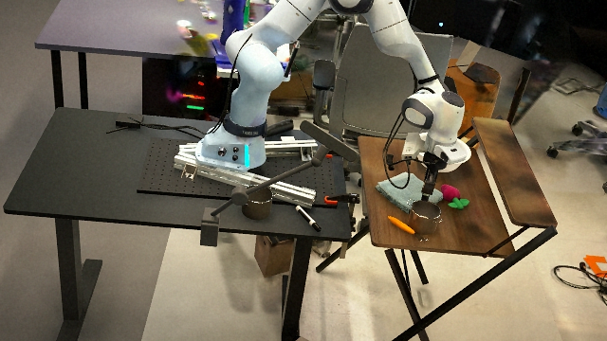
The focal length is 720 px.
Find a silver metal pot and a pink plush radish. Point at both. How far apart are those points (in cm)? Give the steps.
Silver metal pot: at (422, 213), depth ≈ 228.4 cm
Pink plush radish: at (452, 192), depth ≈ 236.7 cm
Difference across the image ≈ 13.0 cm
Depth difference = 236.7 − 228.4 = 8.3 cm
Straight-line distance = √(difference across the image² + depth difference²) = √(13.0² + 8.3²) = 15.4 cm
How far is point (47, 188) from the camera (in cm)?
212.7
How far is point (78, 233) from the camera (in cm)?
248.1
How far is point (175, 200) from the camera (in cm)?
215.8
